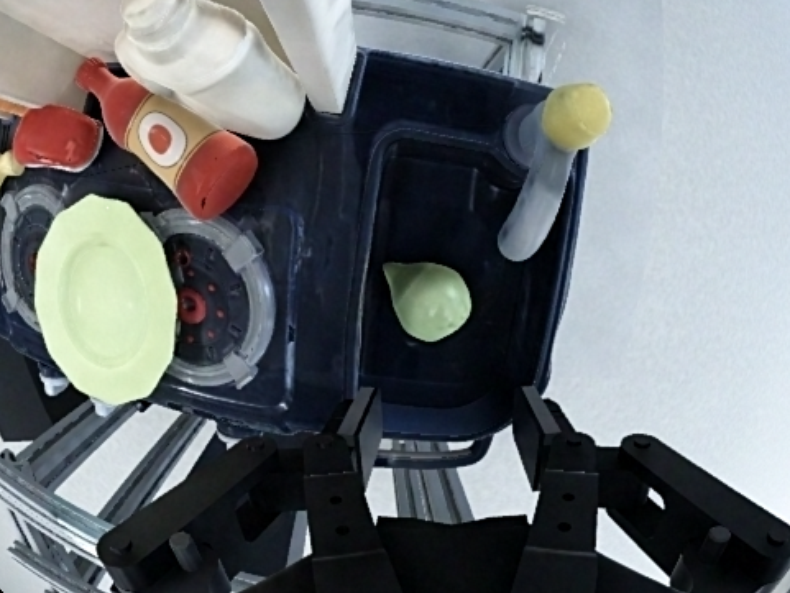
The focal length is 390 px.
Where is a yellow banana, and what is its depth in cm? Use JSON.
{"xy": [10, 168], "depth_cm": 11.0}
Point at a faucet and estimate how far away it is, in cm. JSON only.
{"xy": [554, 145], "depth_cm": 13.2}
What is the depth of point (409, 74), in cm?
16.0
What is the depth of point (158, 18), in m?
0.063
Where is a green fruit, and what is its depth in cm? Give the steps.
Location: (426, 303)
Opposite edges: (421, 263), (441, 338)
Span in the image = √((441 − 421)² + (338 − 263)²) = 78 px
True span ≈ 3.4 cm
Depth = focal length × true span / span in the image = 390 × 3.4 / 78 = 17.0 cm
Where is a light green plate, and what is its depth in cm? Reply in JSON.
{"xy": [89, 293], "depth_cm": 13.0}
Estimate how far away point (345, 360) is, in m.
0.162
